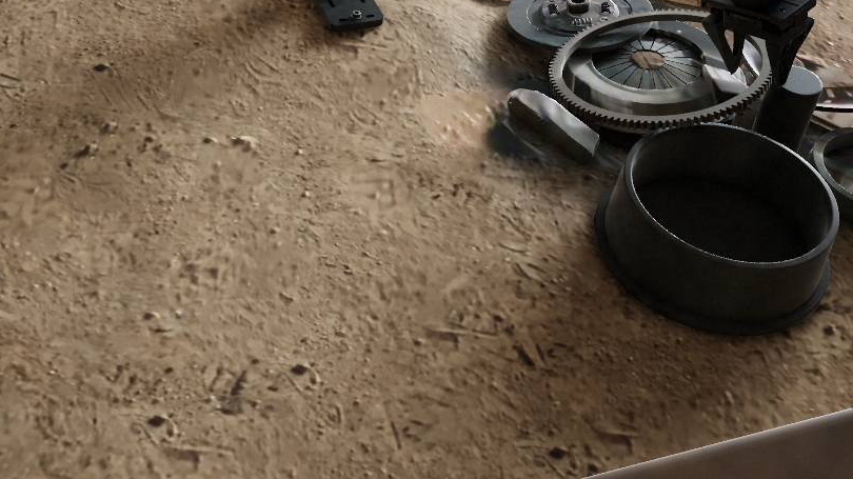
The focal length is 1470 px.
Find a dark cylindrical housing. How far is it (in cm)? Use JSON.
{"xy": [702, 208], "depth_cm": 160.9}
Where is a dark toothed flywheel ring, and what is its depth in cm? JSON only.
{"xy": [598, 116], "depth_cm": 160.7}
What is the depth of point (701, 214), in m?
1.603
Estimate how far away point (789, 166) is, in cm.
157.9
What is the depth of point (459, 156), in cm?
165.3
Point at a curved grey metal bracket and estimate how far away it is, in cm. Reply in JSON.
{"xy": [539, 111], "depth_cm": 168.1}
